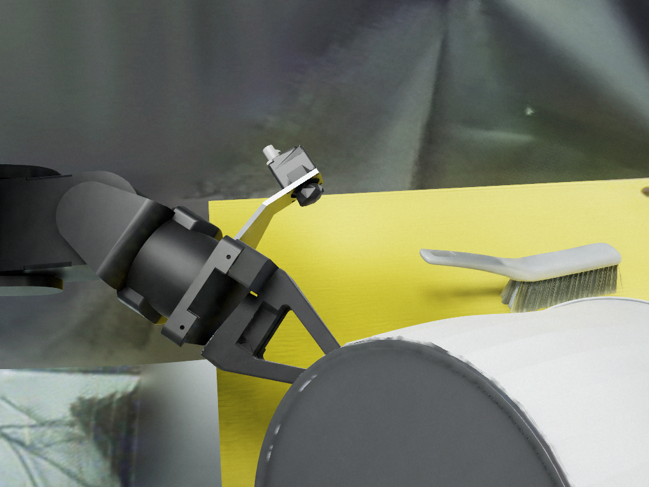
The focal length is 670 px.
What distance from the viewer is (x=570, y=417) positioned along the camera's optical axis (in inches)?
10.35

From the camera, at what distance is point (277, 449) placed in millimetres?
344

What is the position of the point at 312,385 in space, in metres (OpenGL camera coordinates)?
(-0.006, -0.070, -0.331)

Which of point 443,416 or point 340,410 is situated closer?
point 443,416

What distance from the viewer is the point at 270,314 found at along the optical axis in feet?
1.30

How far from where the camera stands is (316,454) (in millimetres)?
325

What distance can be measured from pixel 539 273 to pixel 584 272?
6.8cm

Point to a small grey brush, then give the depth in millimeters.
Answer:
(599,262), 747 millimeters

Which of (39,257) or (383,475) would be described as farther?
(39,257)

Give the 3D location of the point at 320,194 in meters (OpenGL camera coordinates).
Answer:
(-0.003, 0.031, -0.419)

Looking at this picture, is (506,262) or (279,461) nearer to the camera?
(279,461)

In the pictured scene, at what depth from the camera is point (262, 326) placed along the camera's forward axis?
1.294ft

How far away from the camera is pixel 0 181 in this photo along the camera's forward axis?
0.41 meters

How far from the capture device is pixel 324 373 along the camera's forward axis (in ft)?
1.07

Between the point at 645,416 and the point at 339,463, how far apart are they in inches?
5.38

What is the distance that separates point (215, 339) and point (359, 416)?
11.4 centimetres

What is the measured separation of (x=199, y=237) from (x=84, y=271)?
0.256 ft

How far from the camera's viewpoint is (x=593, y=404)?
27.7 cm
